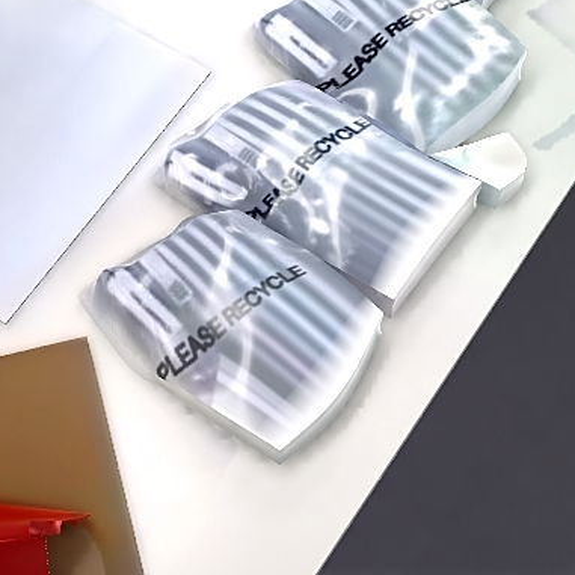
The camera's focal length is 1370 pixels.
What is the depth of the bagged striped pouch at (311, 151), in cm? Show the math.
Actual size ≈ 35.1 cm
Opposite edges: (225, 104), (457, 230)
Size in pixels = sqrt((457 - 225)^2 + (230 - 104)^2) = 264 px
Distance = focal length * actual size / size in pixels = 1370 * 35.1 / 264 = 182.1 cm
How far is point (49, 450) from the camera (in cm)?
170.1
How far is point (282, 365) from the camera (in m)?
1.680
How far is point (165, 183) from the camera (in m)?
1.849
